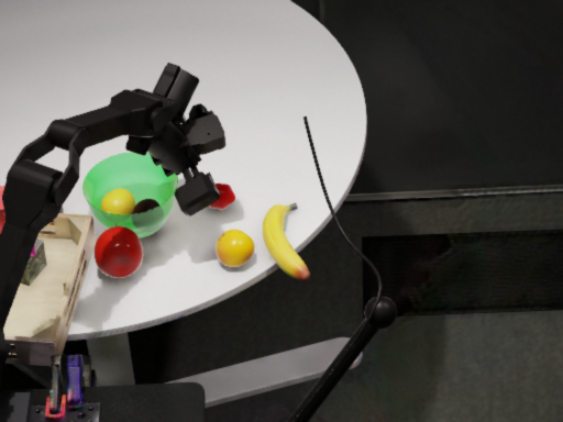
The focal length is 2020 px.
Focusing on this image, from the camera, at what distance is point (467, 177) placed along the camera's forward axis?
432.7cm

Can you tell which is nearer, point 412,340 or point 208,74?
point 208,74

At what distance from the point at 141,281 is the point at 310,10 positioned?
42.17 inches

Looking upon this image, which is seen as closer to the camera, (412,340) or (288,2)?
(288,2)

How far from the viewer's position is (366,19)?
4.04 metres

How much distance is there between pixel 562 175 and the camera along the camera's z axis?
14.197ft

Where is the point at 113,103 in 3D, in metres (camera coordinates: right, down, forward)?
(-0.245, -0.157, 2.946)

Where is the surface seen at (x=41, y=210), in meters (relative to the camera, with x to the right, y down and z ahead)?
(-0.329, -0.001, 2.766)

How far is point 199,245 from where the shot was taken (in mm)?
3213

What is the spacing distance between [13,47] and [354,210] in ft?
3.34

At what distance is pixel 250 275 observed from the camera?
3156mm

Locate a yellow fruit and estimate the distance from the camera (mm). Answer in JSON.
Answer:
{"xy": [227, 251], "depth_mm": 3138}

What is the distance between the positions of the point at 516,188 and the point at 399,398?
2.088 ft

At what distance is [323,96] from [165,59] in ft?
1.00

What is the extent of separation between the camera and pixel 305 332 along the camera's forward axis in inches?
161.26

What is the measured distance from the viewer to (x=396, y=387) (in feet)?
13.03

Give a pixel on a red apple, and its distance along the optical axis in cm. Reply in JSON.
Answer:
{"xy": [110, 248], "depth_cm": 312.0}

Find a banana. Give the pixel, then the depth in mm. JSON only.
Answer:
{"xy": [269, 228], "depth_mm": 3182}

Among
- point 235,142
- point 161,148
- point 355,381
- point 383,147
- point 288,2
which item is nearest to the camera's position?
point 161,148

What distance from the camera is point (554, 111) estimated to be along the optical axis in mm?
4207
